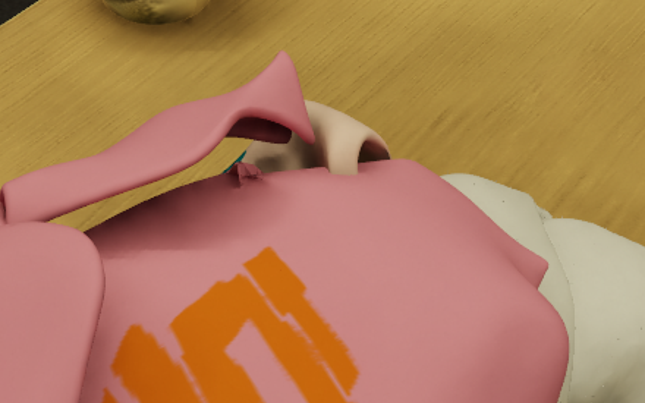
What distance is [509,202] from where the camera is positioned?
432 millimetres

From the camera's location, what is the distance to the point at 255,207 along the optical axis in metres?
0.355

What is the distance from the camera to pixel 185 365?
310 mm

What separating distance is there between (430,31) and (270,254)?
11.93 inches

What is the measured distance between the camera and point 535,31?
619 mm

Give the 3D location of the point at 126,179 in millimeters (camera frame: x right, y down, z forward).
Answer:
(-51, -6, 322)

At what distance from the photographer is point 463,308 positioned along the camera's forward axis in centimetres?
33.0

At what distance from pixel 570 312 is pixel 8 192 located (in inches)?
7.64

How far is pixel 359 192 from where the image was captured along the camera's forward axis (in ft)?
1.176

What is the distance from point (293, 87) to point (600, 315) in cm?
13.5

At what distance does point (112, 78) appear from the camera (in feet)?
1.900

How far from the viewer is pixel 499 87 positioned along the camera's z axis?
58.9 cm

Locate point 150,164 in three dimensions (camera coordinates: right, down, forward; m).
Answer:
(-0.046, -0.010, 0.325)

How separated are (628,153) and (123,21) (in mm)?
252

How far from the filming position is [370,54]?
1.968 feet

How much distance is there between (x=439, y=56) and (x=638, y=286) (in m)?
0.200

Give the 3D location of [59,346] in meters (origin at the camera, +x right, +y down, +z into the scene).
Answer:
(-0.059, 0.033, 0.279)

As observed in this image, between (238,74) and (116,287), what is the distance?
279mm

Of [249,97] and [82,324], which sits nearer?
[82,324]
